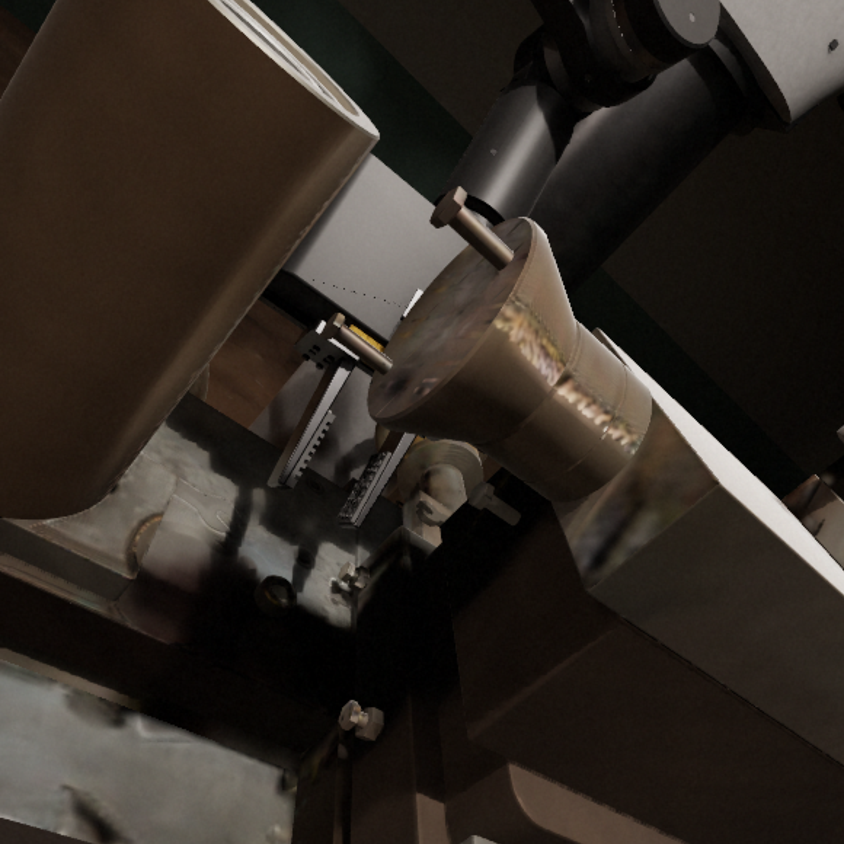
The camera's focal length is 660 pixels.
### Tell me if the small round nut at pixel (277, 603) would slide into a 3.8 cm opening without touching the sides.
Yes.

### distance from camera to the small round nut at pixel (277, 603)? A rough figure will do.
30 cm.

